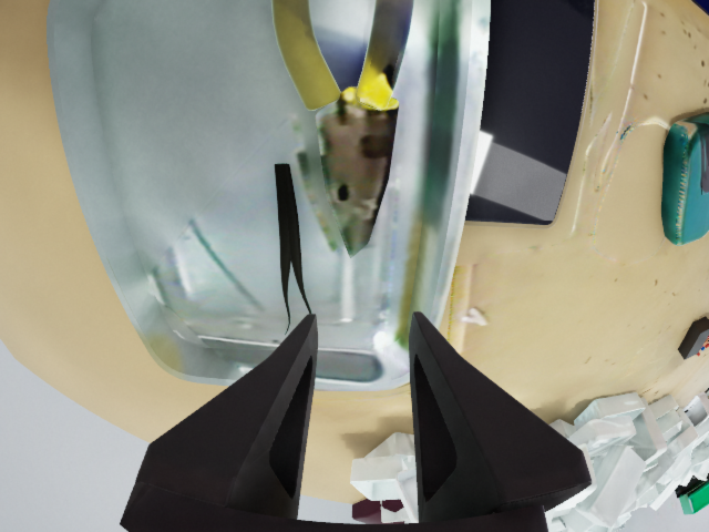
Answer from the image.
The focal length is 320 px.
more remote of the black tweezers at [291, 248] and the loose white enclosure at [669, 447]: The loose white enclosure
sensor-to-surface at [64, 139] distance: 12 cm
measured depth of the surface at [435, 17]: 11 cm
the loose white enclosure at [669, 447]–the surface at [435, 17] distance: 65 cm
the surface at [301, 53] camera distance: 11 cm
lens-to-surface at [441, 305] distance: 17 cm
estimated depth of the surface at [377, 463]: 28 cm
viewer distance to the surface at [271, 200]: 16 cm
